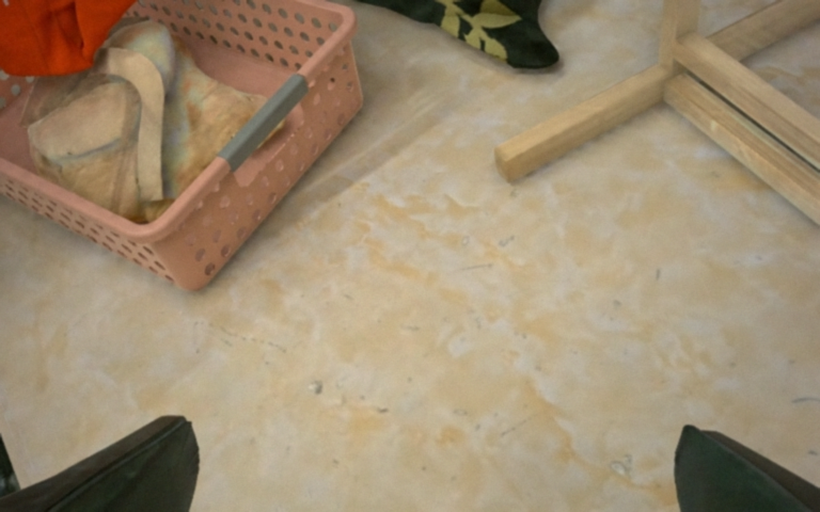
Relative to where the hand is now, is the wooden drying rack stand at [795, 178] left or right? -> right
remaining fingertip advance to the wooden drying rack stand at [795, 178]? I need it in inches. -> 11.5 in
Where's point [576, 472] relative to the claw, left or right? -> right
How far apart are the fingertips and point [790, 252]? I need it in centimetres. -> 38.9 cm
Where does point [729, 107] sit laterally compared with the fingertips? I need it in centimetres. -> right 18.6 cm
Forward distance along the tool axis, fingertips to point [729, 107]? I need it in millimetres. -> 356 mm
